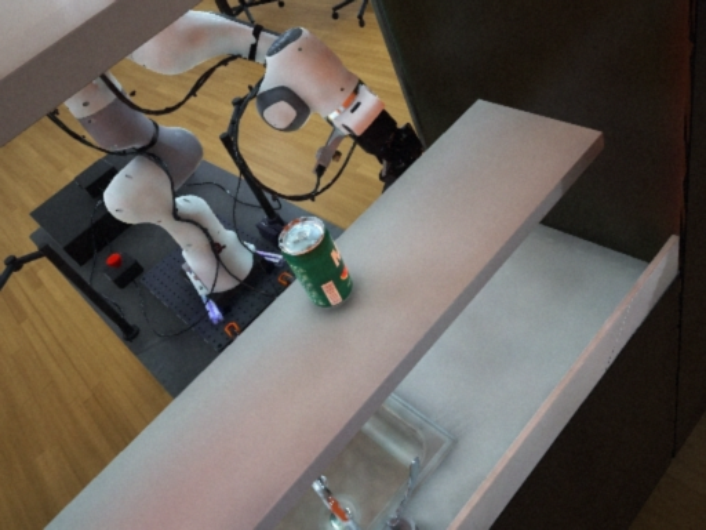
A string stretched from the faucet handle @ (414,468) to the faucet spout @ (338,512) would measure 7.2 inches.
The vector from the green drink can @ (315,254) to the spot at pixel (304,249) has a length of 0.5 inches.
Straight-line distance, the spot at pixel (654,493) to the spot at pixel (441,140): 55.2 inches.
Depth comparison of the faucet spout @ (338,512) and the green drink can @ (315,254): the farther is the faucet spout.
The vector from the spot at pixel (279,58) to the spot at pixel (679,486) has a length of 63.1 inches.
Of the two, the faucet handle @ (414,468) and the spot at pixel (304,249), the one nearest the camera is the spot at pixel (304,249).
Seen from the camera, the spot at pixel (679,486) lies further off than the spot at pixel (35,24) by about 53.1 inches.
